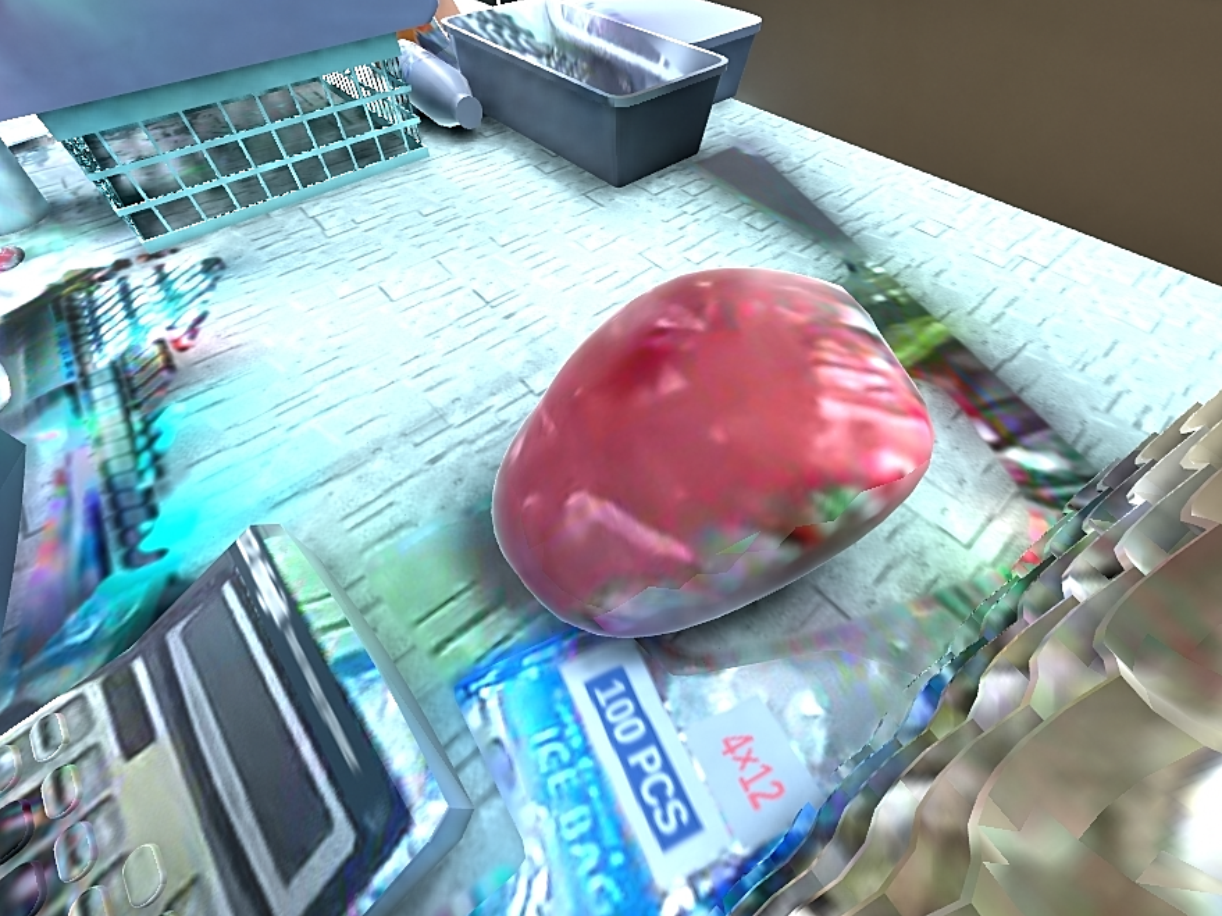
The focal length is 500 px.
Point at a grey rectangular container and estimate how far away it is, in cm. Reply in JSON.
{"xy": [513, 56], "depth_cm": 43.2}
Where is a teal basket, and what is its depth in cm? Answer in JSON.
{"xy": [155, 109], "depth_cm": 33.8}
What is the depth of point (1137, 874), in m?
0.08
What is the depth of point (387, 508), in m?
0.25
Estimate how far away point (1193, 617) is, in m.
0.11
